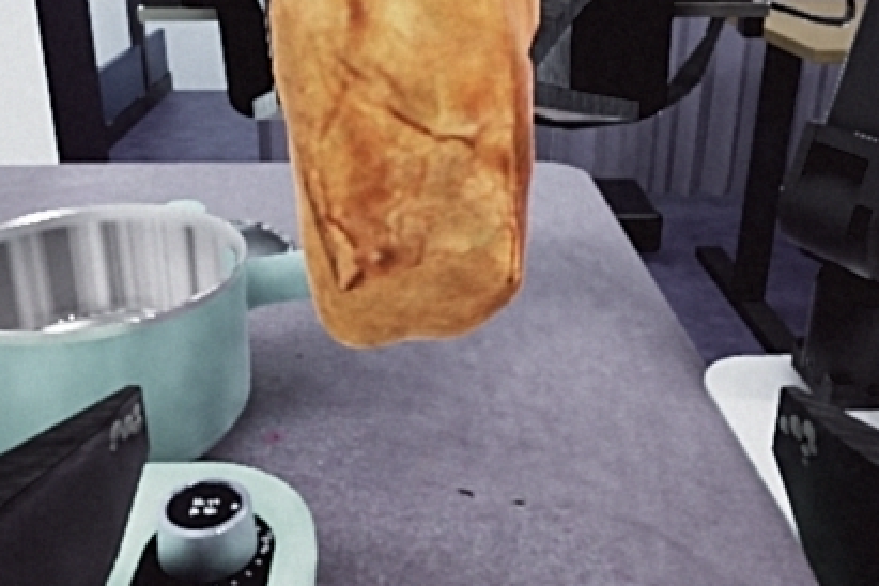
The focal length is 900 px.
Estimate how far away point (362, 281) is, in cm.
17.4
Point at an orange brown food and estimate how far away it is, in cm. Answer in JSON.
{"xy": [379, 223], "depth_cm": 16.6}
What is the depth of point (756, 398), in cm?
51.4
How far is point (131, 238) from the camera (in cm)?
54.1
